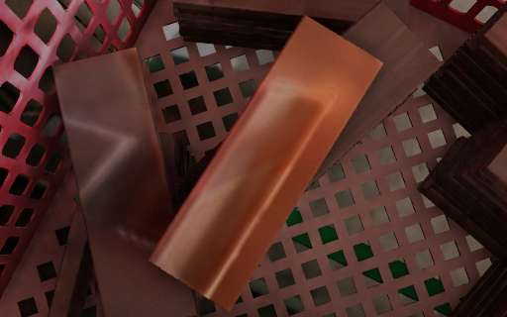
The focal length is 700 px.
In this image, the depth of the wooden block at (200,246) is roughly 13.5 inches.
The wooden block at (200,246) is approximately 1.9 inches in width.
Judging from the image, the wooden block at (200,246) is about 5.7 inches long.
